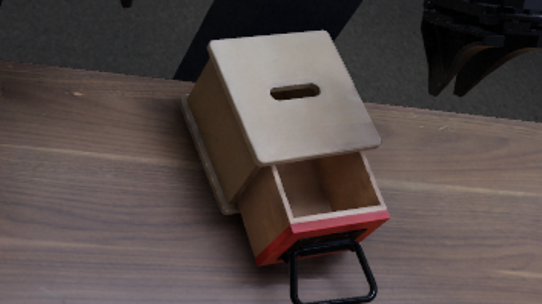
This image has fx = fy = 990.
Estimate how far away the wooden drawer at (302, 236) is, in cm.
101.2
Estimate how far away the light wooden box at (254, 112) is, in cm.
106.6
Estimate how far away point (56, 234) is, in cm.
97.7
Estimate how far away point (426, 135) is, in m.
1.204
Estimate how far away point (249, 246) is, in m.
1.036
